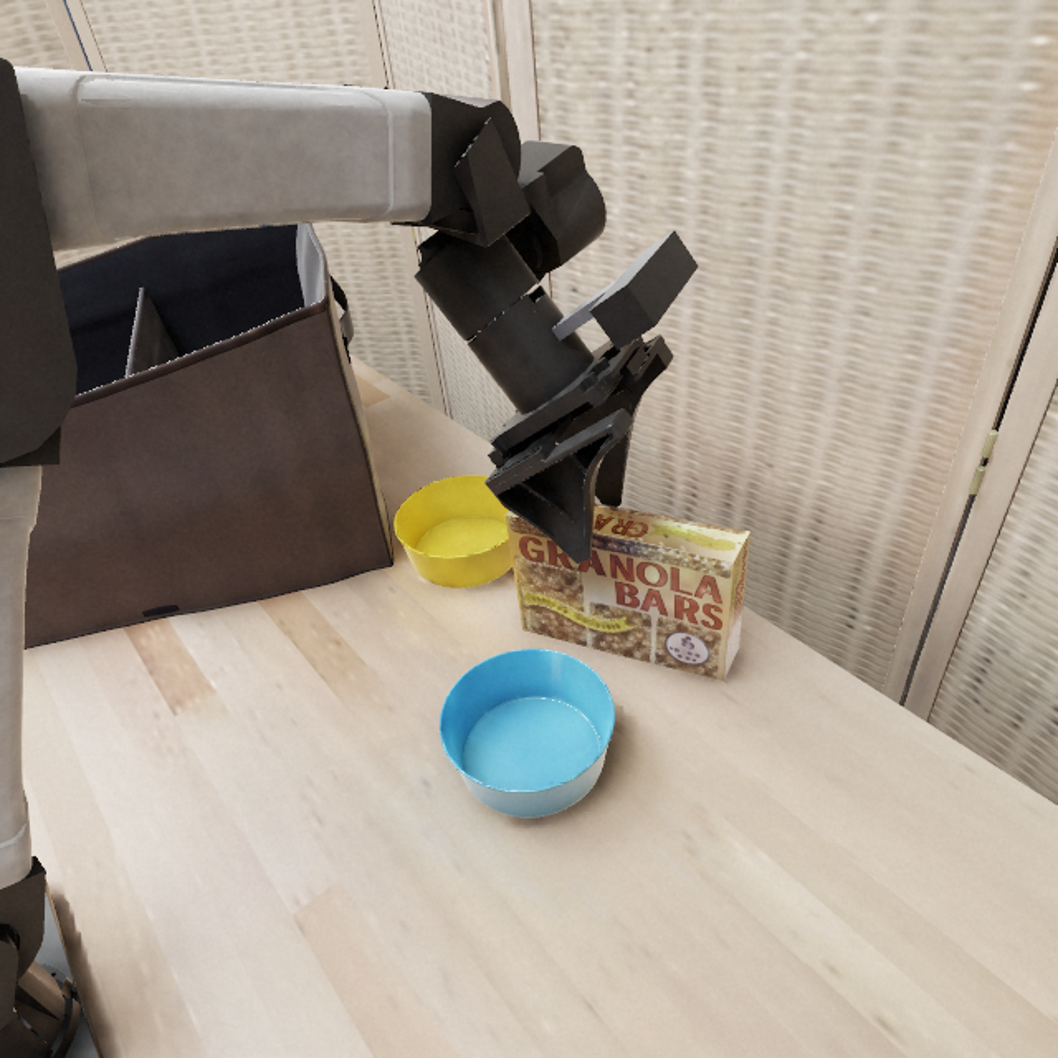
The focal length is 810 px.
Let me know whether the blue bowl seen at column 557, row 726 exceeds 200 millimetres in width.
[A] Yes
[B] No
[B]
